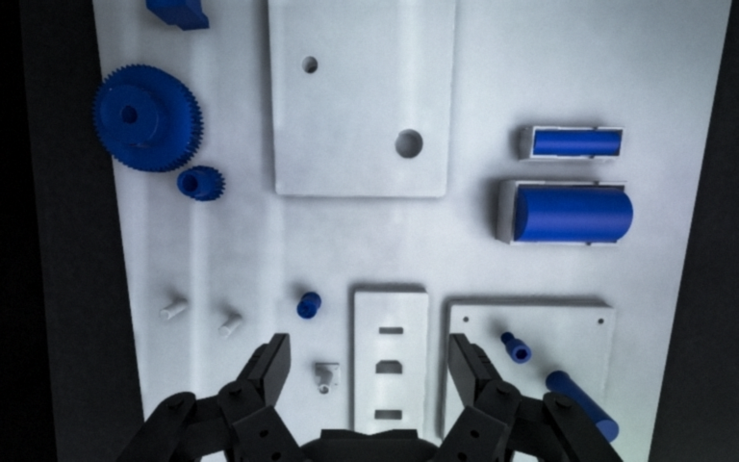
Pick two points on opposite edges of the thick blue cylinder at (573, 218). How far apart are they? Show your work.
Real size ≈ 3.1 cm
Edges: (573, 187), (573, 241)
Apparent size = 241 - 187 = 54 px
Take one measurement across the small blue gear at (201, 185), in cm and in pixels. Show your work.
Real size ≈ 2.2 cm
Edges: (201, 165), (201, 201)
Apparent size = 201 - 165 = 36 px
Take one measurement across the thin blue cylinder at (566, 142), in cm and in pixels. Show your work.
Real size ≈ 5.0 cm
Edges: (534, 142), (619, 143)
Apparent size = sqrt((619 - 534)^2 + (143 - 142)^2) = 85 px
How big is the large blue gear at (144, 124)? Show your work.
Real size ≈ 6.3 cm
Edges: (123, 164), (171, 75)
Apparent size = sqrt((171 - 123)^2 + (164 - 75)^2) = 101 px
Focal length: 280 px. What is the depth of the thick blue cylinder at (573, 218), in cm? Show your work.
Depth = focal length * real size / apparent size = 280 * 3.1 / 54 = 16.1 cm
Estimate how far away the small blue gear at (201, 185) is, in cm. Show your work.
Depth = focal length * real size / apparent size = 280 * 2.2 / 36 = 17.1 cm
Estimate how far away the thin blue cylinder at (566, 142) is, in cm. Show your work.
Depth = focal length * real size / apparent size = 280 * 5.0 / 85 = 16.5 cm
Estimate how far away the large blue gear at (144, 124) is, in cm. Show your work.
Depth = focal length * real size / apparent size = 280 * 6.3 / 101 = 17.5 cm
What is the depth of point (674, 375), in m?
0.21
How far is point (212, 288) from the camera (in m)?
0.20
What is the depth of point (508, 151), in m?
0.18
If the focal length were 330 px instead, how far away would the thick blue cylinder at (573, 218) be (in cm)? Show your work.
Depth = focal length * real size / apparent size = 330 * 3.1 / 54 = 18.9 cm
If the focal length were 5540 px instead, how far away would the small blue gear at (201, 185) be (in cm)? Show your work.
Depth = focal length * real size / apparent size = 5540 * 2.2 / 36 = 338.6 cm
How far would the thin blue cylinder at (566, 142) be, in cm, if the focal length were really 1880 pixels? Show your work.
Depth = focal length * real size / apparent size = 1880 * 5.0 / 85 = 110.6 cm
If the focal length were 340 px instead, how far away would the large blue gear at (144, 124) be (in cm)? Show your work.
Depth = focal length * real size / apparent size = 340 * 6.3 / 101 = 21.2 cm
